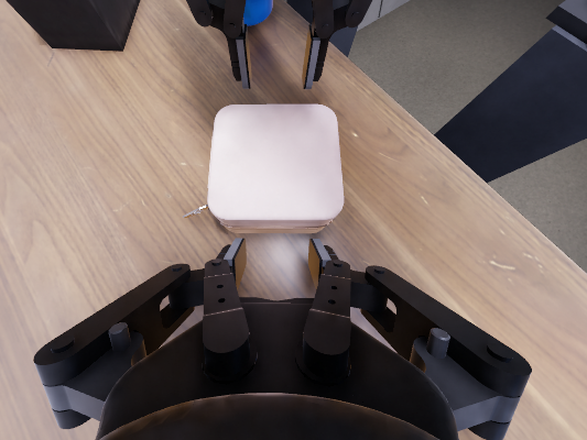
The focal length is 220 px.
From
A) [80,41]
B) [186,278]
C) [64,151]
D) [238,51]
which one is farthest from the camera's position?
[80,41]

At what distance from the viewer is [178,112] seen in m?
0.219

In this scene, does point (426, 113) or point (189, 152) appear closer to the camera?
point (189, 152)

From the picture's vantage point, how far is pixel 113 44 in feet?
0.740

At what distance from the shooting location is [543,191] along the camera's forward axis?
1.279 m

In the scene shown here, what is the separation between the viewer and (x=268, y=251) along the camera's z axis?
0.626ft

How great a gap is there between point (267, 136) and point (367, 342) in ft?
0.474

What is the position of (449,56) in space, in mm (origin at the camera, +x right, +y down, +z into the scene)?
(975, -1048, 1489)

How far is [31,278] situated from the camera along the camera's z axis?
0.164 meters

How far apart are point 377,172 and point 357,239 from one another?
7.2 centimetres

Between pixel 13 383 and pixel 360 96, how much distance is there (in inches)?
15.88

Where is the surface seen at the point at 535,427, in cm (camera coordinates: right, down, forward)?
(17.4, 15.2, 17.8)

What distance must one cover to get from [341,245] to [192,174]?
159mm

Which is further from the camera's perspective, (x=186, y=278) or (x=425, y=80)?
(x=425, y=80)

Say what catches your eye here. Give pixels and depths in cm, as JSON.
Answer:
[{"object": "pink square box", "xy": [278, 168], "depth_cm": 15.6}]

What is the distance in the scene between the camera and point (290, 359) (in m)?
0.059

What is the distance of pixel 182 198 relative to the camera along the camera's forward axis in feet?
0.642

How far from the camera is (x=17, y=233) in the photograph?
0.563ft
